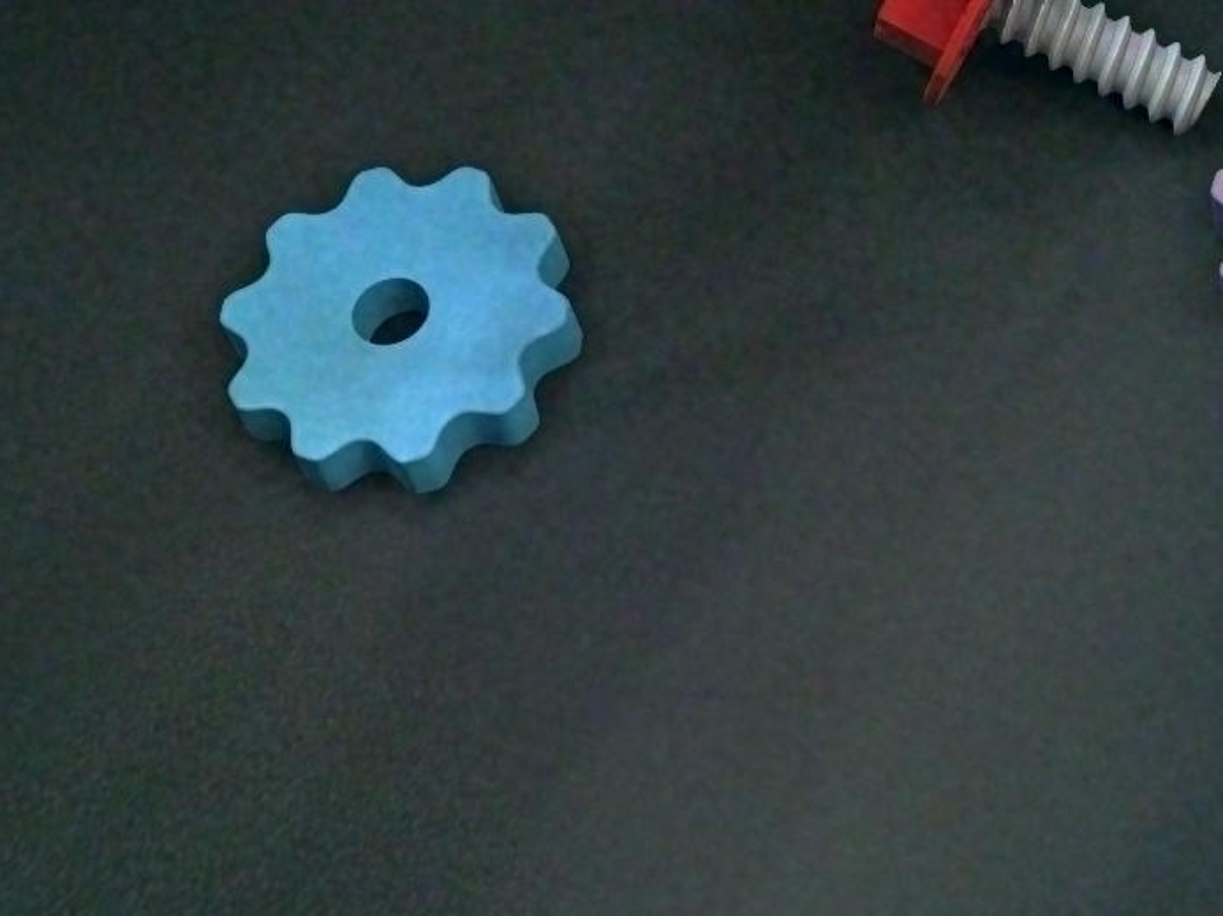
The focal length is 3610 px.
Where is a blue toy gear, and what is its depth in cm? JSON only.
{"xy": [448, 372], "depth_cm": 51.4}
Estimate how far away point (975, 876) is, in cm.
46.5
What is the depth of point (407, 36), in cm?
56.1
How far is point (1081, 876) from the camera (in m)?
0.46
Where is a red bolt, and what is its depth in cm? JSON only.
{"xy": [1095, 44], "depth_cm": 51.0}
